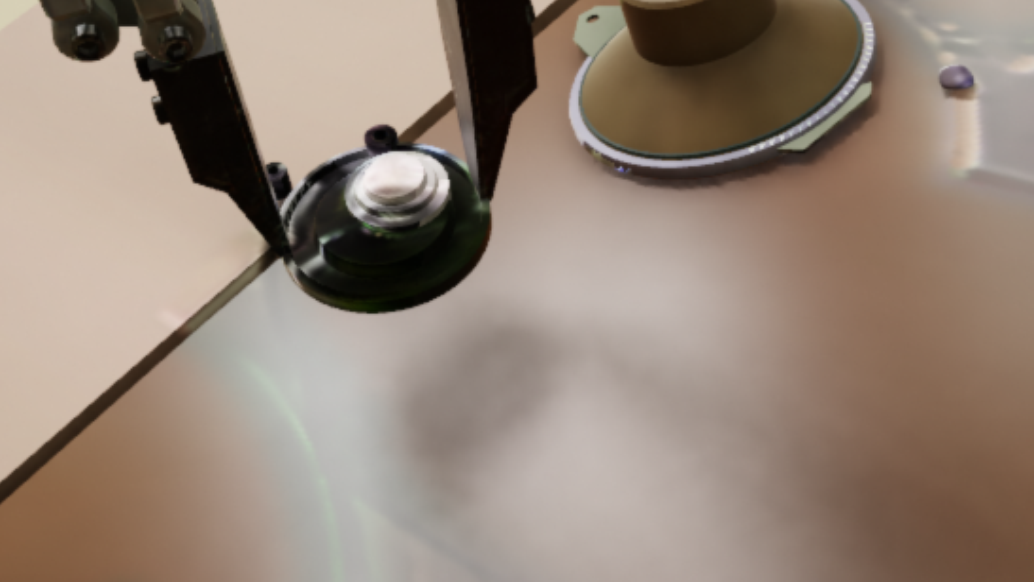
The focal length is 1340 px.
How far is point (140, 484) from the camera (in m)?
0.288
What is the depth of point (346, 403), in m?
0.283
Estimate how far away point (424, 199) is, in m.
0.262
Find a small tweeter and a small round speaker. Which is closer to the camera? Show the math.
Small tweeter: pixel (405, 256), depth ≈ 25.8 cm
Small round speaker: pixel (681, 106), depth ≈ 29.3 cm
Compare the depths: 25.8 < 29.3
Answer: small tweeter
